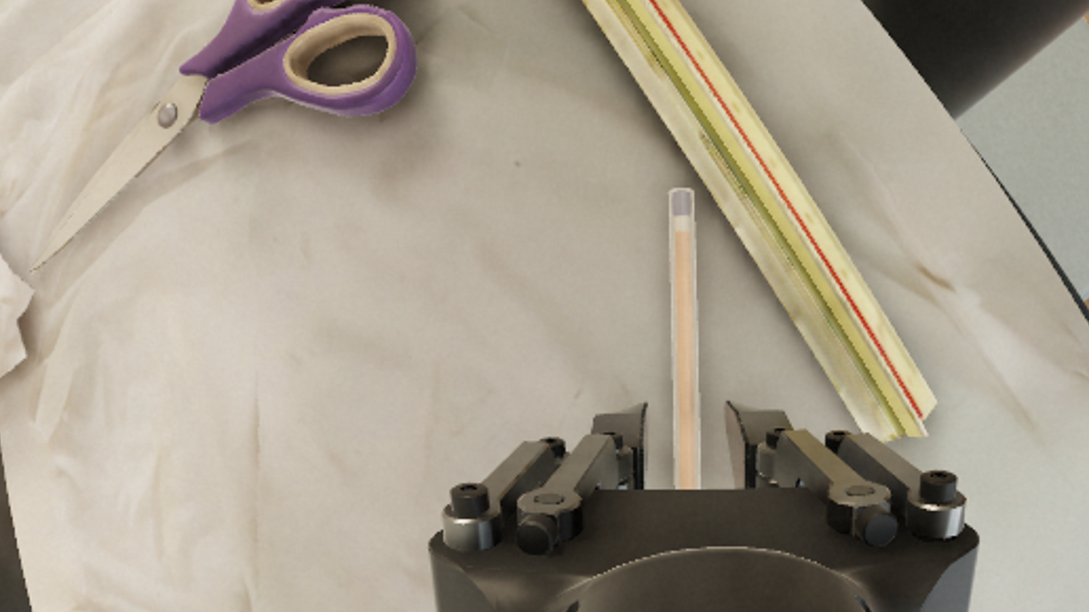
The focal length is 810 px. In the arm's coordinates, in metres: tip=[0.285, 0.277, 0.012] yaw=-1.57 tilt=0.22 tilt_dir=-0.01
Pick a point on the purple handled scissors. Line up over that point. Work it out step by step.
Purple handled scissors: pixel (247, 43)
Going straight down, the gripper lands at: (686, 410)
Error right in the image ≈ -0.147 m
Error up in the image ≈ 0.124 m
Image right, in the arm's axes = (cos(yaw), sin(yaw)) = (cos(-1.57), sin(-1.57)) = (0.001, -1.000)
Image up, in the arm's axes = (-sin(yaw), cos(yaw)) = (1.000, 0.001)
Move = error right · image right + error up · image up = -0.147 · (0.001, -1.000) + 0.124 · (1.000, 0.001) = (0.124, 0.147) m
Target = tip + move = (0.285, 0.277) + (0.124, 0.147) = (0.409, 0.424) m
Distance to move = √(0.124² + 0.147²) = 0.192 m
Already lined up (within 0.02 m)? 0.192 ≥ 0.02, so no
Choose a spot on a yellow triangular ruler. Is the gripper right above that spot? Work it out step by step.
Yellow triangular ruler: pixel (689, 108)
Going straight down, the gripper lands at: (686, 410)
Error right in the image ≈ 0.003 m
Error up in the image ≈ 0.091 m
Image right, in the arm's axes = (cos(yaw), sin(yaw)) = (cos(-1.57), sin(-1.57)) = (0.001, -1.000)
Image up, in the arm's axes = (-sin(yaw), cos(yaw)) = (1.000, 0.001)
Move = error right · image right + error up · image up = 0.003 · (0.001, -1.000) + 0.091 · (1.000, 0.001) = (0.091, -0.003) m
Target = tip + move = (0.285, 0.277) + (0.091, -0.003) = (0.376, 0.274) m
Distance to move = √(0.091² + (-0.003)²) = 0.091 m
Lined up (within 0.02 m)? 0.091 ≥ 0.02, so no
